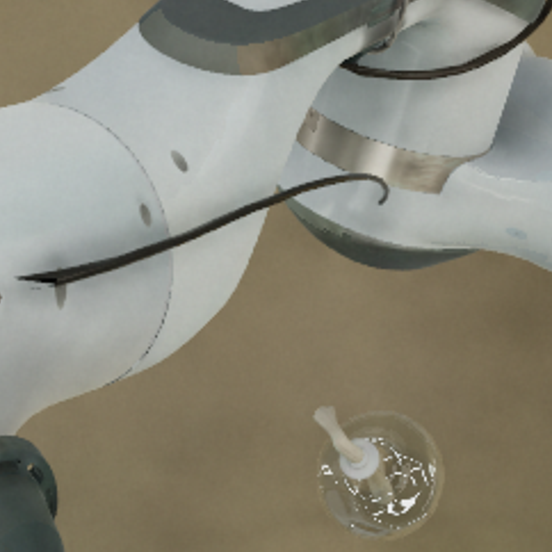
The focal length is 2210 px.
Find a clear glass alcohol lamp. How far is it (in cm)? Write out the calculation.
Location: (420, 461)
Opposite edges: (380, 411), (380, 540)
Size in the image = 540 - 411 = 129 px
True size ≈ 7.4 cm
Depth = focal length * true size / size in the image = 2210 * 7.4 / 129 = 126.8 cm
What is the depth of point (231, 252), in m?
0.832
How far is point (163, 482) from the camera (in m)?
1.369
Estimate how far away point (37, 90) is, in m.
1.490
